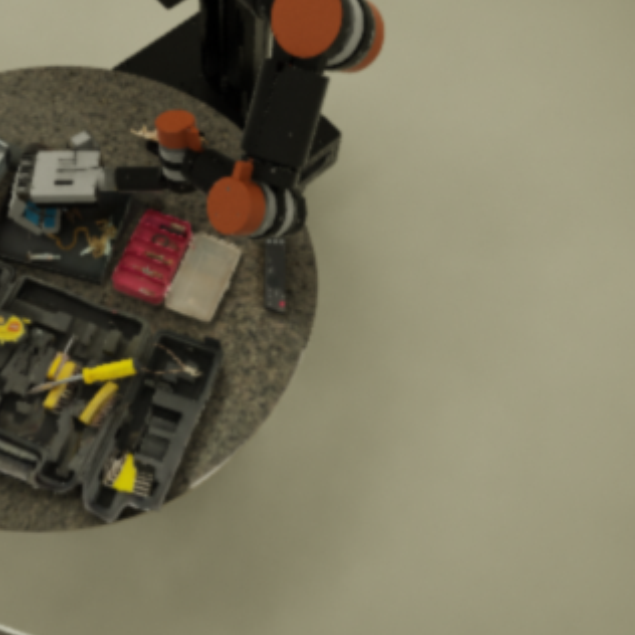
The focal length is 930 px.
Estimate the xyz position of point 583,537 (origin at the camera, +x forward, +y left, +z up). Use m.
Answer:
(2.429, -0.708, -0.585)

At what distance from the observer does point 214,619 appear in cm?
226.5

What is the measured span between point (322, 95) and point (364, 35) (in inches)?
4.74

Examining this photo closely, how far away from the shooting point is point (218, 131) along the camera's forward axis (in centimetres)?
195.4

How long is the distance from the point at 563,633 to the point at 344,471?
0.70 metres

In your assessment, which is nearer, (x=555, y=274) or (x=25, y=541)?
(x=25, y=541)

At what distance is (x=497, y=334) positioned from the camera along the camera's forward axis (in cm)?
264.7

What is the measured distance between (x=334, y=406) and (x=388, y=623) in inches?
23.02

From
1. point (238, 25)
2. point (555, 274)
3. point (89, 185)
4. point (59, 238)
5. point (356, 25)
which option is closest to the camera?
point (356, 25)

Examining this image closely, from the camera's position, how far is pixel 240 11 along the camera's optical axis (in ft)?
6.70

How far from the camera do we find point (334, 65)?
58.95 inches

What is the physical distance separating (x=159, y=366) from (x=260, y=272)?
273 mm

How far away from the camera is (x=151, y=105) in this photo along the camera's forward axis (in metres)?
1.97

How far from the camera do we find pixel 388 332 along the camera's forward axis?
2.62 m

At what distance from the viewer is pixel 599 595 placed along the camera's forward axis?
7.775 ft

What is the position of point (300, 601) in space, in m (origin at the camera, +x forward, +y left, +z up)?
(2.300, 0.043, -0.711)

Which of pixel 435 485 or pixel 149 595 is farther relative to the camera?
pixel 435 485
